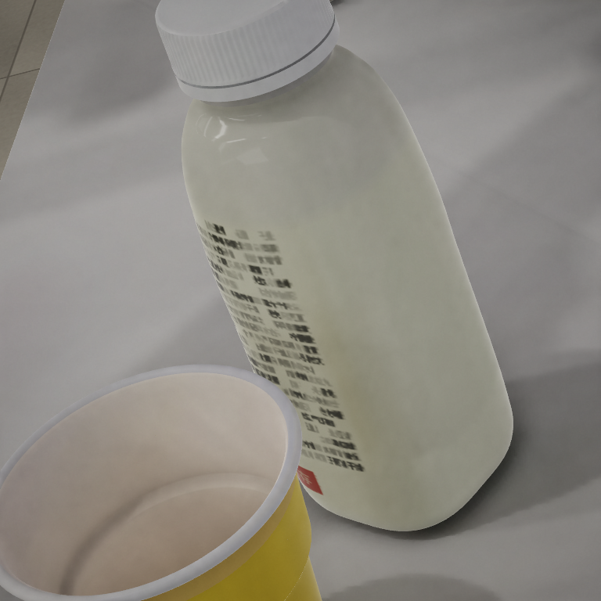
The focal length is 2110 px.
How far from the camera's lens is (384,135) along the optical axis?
0.482 metres

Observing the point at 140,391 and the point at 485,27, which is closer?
the point at 140,391

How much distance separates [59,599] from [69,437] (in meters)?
0.060

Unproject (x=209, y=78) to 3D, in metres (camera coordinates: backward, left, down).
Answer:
(-0.468, 0.020, -0.049)

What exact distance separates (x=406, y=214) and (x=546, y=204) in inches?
6.01

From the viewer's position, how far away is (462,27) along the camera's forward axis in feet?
2.432

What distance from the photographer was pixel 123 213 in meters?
0.712

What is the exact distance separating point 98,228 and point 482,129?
0.438 ft

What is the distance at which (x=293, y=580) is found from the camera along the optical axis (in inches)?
17.73

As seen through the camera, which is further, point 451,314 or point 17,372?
point 17,372

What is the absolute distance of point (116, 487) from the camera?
0.489 meters

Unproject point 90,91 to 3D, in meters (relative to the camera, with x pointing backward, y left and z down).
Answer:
(-0.794, 0.079, -0.079)

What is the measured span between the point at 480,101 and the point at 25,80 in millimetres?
1831

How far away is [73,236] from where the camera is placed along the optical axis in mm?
710

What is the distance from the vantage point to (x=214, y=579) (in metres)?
0.431

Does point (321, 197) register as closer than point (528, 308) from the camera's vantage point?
Yes

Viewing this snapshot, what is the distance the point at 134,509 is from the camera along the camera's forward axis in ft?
1.614

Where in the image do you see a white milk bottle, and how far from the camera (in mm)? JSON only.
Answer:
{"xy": [336, 170], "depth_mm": 474}
